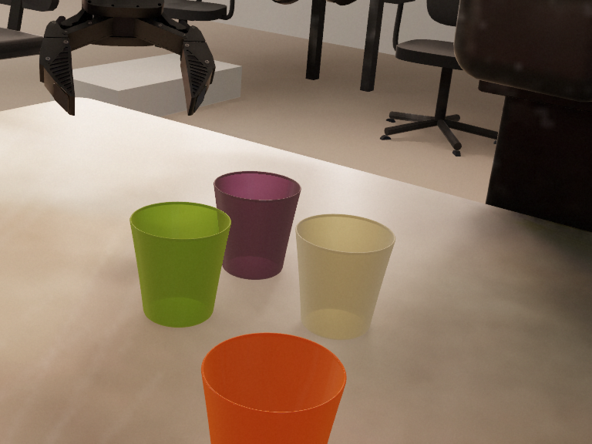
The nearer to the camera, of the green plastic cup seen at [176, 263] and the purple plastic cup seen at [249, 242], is the green plastic cup.
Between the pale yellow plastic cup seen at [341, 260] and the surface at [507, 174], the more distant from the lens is the surface at [507, 174].
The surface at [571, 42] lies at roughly 75.2 cm from the camera.
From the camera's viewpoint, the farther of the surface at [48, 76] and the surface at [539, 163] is the surface at [539, 163].
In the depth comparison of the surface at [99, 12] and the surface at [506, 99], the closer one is the surface at [99, 12].
